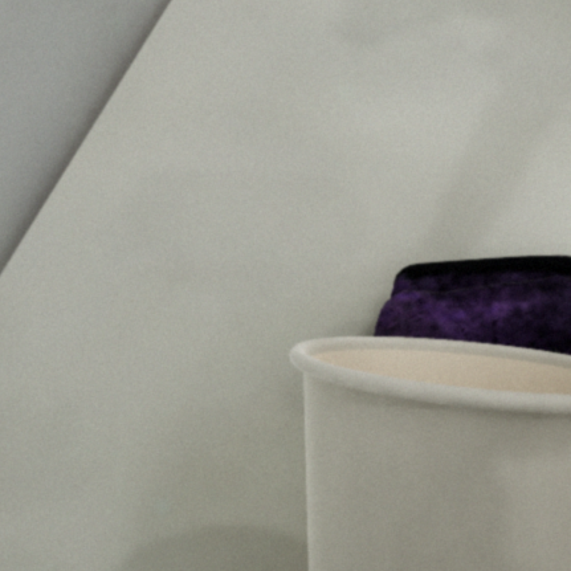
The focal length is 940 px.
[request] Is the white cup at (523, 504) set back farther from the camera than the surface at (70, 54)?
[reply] No
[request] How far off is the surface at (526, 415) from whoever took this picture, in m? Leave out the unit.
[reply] 0.157
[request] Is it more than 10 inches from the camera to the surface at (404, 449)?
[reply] No
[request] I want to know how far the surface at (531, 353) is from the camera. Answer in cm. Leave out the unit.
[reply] 21.7
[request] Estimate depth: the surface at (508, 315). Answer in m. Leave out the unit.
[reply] 0.386
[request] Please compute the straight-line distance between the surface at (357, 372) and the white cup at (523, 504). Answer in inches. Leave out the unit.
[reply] 1.4
